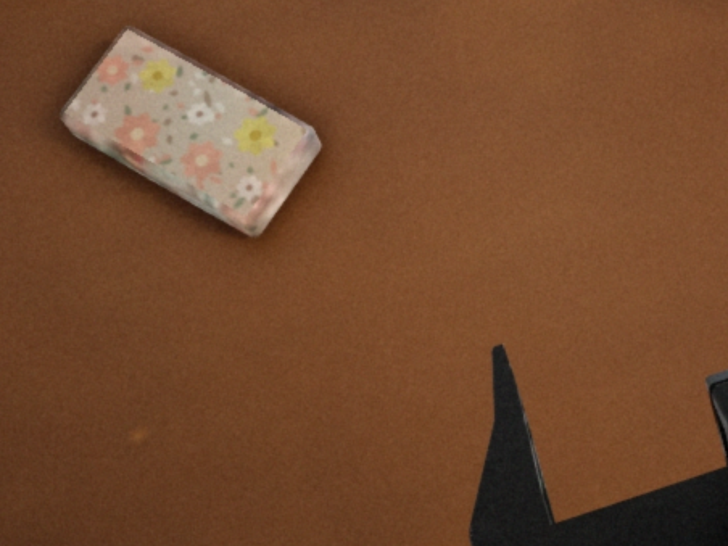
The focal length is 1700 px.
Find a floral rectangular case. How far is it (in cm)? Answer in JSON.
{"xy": [202, 140], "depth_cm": 75.4}
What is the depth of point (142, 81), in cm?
76.7
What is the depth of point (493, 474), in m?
0.43
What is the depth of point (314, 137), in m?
0.76
